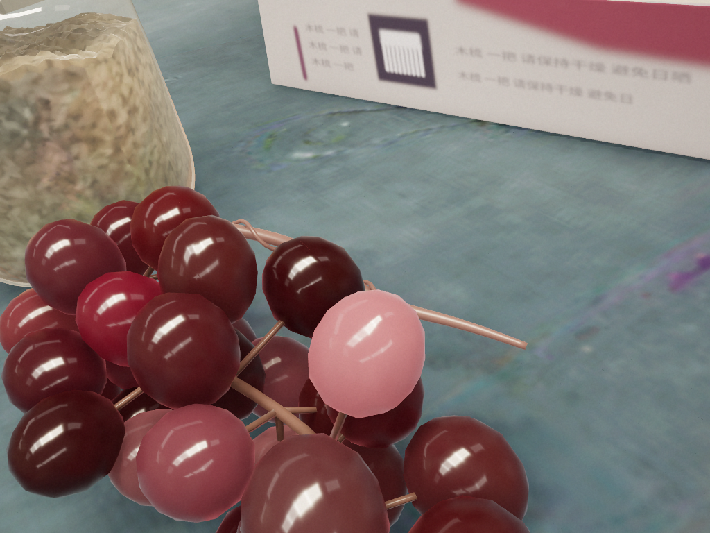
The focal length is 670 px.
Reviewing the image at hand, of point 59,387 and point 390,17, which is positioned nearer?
point 59,387

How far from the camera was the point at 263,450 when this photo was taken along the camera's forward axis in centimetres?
12.3

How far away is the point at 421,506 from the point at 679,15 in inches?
5.67

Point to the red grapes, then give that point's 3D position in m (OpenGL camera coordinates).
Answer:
(203, 443), at (-0.022, -0.026, -0.099)

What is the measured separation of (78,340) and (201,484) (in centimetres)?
4.8

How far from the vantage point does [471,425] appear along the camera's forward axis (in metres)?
0.107

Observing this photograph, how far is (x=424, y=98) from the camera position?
253 mm

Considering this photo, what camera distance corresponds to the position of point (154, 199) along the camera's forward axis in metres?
0.136

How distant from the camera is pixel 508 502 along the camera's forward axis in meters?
0.103

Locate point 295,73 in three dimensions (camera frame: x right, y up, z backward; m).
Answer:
(-0.026, 0.084, -0.294)

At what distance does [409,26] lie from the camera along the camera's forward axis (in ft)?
0.780

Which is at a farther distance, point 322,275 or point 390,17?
point 390,17

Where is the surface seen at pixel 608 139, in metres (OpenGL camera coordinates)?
(0.080, 0.040, -0.212)

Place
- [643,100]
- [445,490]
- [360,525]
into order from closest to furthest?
[360,525] → [445,490] → [643,100]

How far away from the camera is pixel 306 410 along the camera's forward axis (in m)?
0.126

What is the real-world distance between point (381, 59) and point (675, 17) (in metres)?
0.110

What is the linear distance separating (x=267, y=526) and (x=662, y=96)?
168 mm

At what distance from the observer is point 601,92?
20.3 cm
